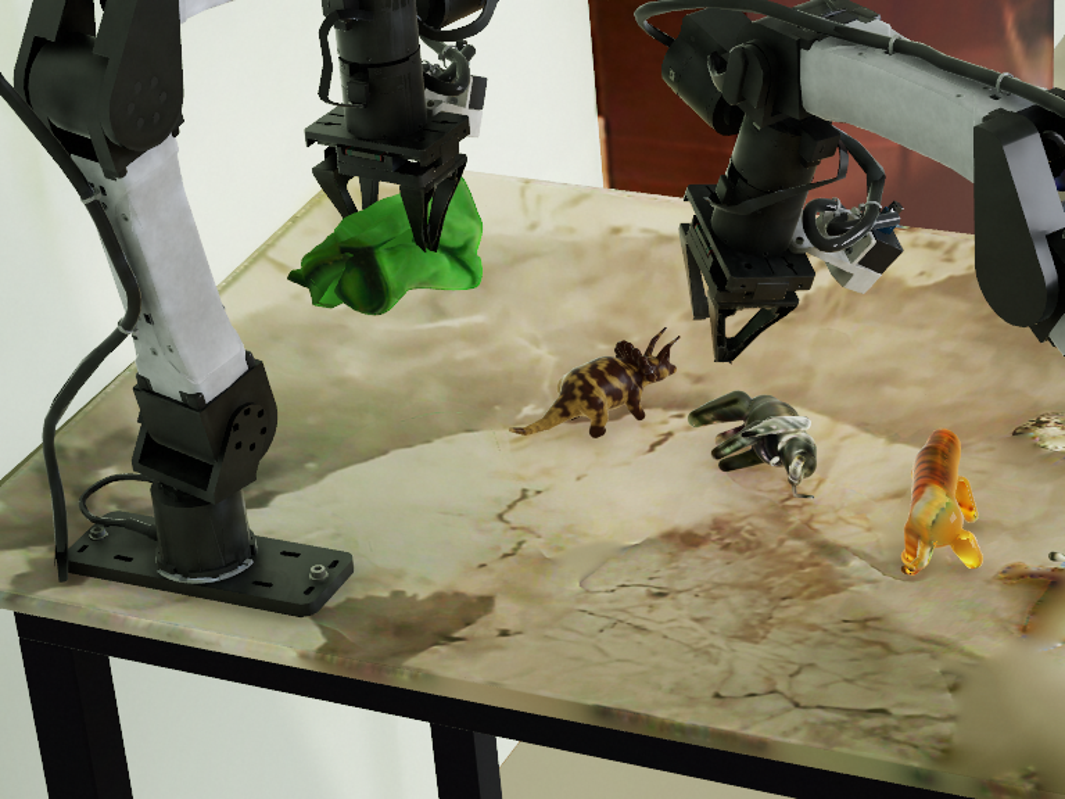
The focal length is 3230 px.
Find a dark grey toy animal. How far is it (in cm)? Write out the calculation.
Position in the image: (775, 434)
Edge pixels: (746, 467), (772, 396)
Size in pixels = sqrt((772 - 746)^2 + (467 - 396)^2) = 76 px
Real size: about 5.7 cm
Depth = focal length * real size / size in pixels = 3230 * 5.7 / 76 = 242.2 cm
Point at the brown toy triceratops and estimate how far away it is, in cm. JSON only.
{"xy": [621, 373], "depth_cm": 235.0}
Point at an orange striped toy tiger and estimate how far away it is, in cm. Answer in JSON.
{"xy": [935, 462], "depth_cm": 218.9}
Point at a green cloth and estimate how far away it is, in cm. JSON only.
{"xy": [347, 265], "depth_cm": 223.3}
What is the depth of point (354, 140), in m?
2.23
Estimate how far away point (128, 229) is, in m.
2.07
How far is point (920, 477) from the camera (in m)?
2.18
